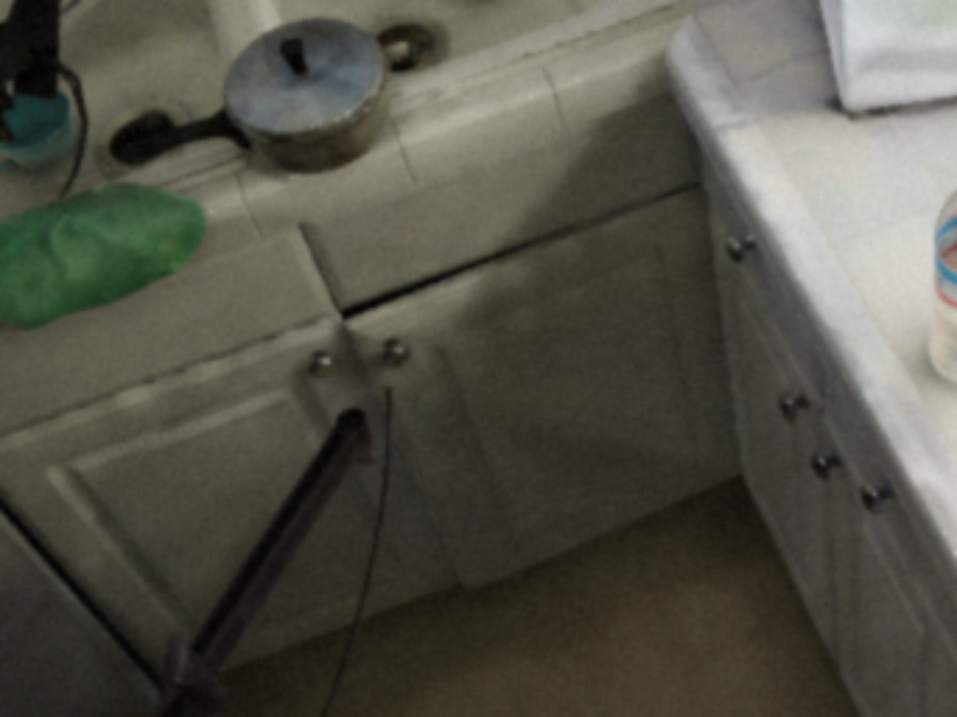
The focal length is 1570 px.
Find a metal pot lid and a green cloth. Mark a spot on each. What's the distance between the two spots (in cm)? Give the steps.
Metal pot lid: pixel (300, 93), depth ≈ 145.9 cm
Green cloth: pixel (12, 253), depth ≈ 148.4 cm
Difference in the image plane ≈ 31.3 cm
Depth difference = 148.4 − 145.9 = 2.5 cm
Distance = √(difference in the image plane² + depth difference²) = √(31.3² + 2.5²) = 31.4 cm
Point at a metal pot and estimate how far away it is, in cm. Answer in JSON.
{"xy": [379, 113], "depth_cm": 148.2}
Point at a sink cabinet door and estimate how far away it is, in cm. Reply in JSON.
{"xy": [614, 312], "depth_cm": 180.7}
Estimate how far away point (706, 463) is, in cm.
212.9
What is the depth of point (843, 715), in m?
2.06
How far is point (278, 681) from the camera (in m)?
2.21
